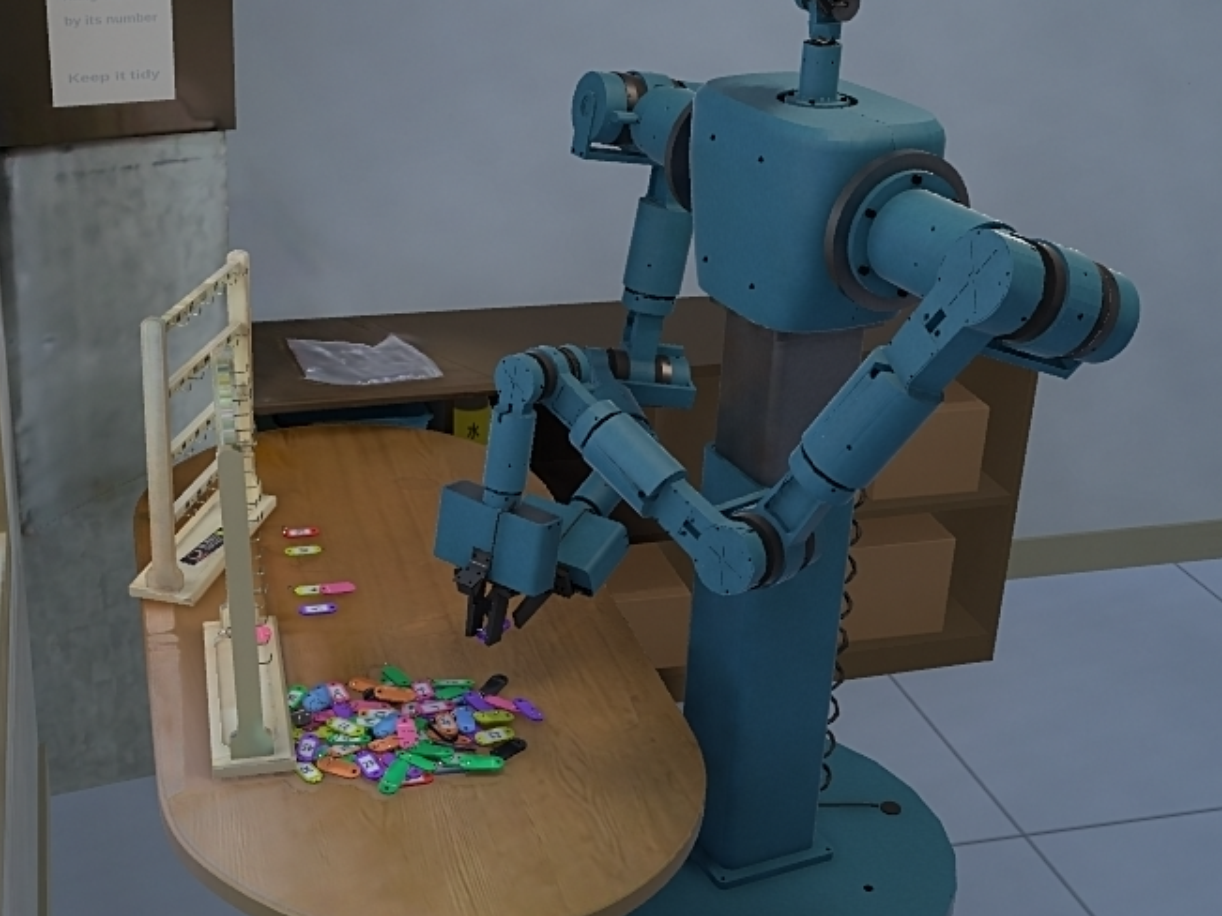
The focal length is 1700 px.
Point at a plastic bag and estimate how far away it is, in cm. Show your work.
Position in the image: (312, 359)
Opposite edges: (298, 362), (431, 360)
Size in the image = sqrt((431 - 298)**2 + (362 - 360)**2) = 133 px
Physical size ~ 21.7 cm
Depth = focal length * physical size / size in the image = 1700 * 21.7 / 133 = 277.4 cm
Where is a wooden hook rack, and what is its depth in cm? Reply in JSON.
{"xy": [198, 577], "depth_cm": 221.4}
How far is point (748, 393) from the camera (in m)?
2.008
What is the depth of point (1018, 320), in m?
1.559
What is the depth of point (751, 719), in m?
2.113
